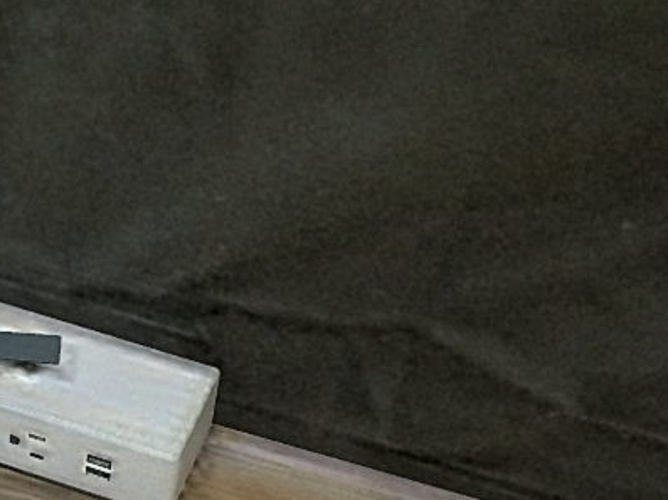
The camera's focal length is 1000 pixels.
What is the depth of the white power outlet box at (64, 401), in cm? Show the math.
Physical span ≈ 8.2 cm
Endpoints: (39, 479), (88, 330)
Span in pixels = √((88 − 39)² + (479 − 330)²) = 157 px
Distance from the camera = focal length × physical span / span in pixels = 1000 × 8.2 / 157 = 52.2 cm
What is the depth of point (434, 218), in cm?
49.1
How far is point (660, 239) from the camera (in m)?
0.461
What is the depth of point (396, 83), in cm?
45.9
